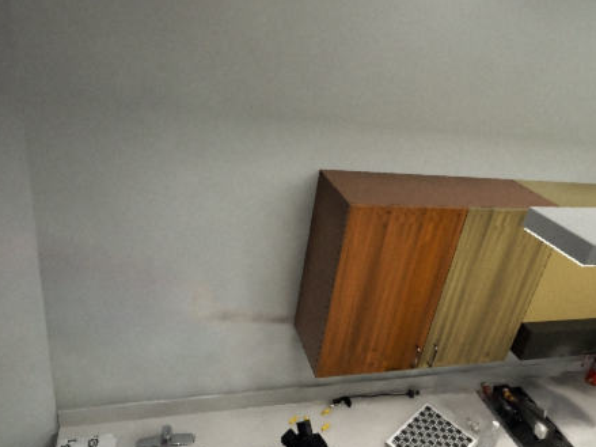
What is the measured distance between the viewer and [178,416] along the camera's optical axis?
7.353 feet

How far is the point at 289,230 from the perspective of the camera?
1.970 m

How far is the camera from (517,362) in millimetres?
2767

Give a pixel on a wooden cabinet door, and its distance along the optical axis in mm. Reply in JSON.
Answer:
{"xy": [399, 313], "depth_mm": 1855}

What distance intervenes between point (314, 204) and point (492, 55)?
90.5cm

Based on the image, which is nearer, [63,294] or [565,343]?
[63,294]

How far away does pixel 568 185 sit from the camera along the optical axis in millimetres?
2195

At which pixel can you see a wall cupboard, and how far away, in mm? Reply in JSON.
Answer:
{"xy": [310, 302], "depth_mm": 1971}

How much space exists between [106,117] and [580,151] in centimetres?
202.8

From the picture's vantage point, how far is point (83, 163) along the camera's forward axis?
1645 millimetres

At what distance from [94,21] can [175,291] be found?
102.5 centimetres

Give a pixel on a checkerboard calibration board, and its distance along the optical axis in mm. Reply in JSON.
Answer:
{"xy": [437, 436], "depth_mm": 2317}

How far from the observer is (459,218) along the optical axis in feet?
5.647

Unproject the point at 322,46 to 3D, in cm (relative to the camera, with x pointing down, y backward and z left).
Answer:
(-61.7, -167.8, -8.6)

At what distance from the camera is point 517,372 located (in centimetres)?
279.0

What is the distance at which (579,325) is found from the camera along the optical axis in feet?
6.956

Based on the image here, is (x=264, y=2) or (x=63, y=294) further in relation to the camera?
(x=63, y=294)

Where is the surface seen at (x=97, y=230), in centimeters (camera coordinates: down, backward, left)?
(2.6, -176.0, 73.9)

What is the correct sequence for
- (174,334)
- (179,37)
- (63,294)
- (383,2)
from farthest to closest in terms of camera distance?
(174,334)
(63,294)
(383,2)
(179,37)

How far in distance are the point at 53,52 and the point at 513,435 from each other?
2.636m
